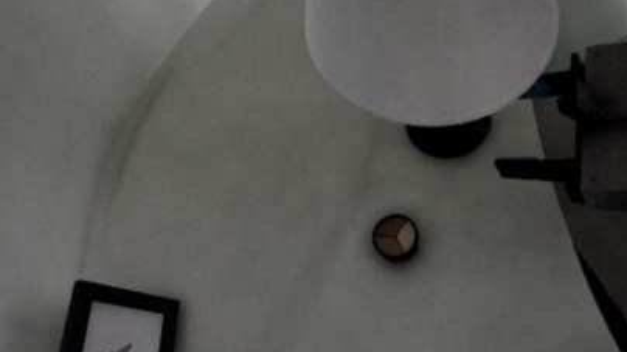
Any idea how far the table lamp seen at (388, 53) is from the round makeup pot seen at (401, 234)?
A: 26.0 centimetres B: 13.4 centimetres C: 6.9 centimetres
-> A
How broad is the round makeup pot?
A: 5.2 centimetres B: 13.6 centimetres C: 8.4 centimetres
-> A
